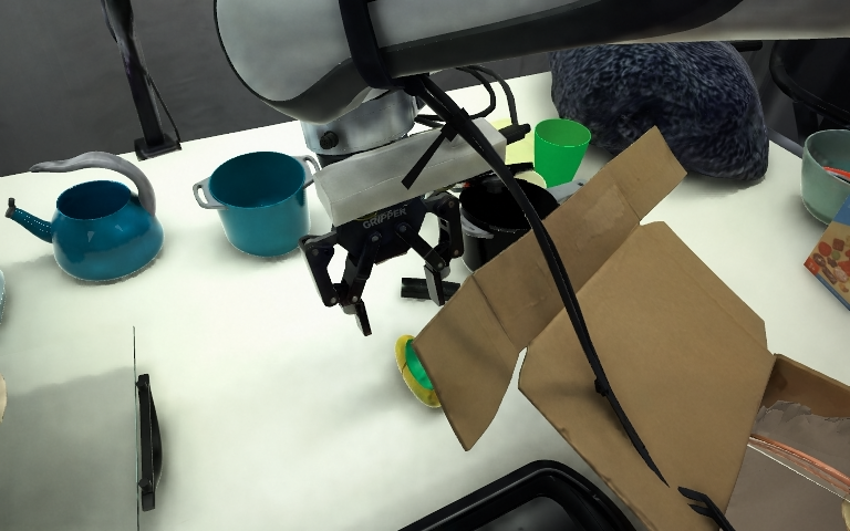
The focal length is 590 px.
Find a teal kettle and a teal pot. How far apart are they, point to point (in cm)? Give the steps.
Teal kettle: pixel (97, 220), depth ≈ 64.8 cm
Teal pot: pixel (268, 181), depth ≈ 77.1 cm
Gap across the image ≈ 16.7 cm
Depth gap = 77.1 − 64.8 = 12.3 cm
Distance = √(gap across the image² + depth gap²) = √(16.7² + 12.3²) = 20.7 cm
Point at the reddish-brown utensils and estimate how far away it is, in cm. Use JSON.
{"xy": [818, 472], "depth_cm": 44.3}
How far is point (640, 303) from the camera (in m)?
0.46
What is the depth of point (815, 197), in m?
0.80
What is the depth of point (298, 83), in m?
0.28
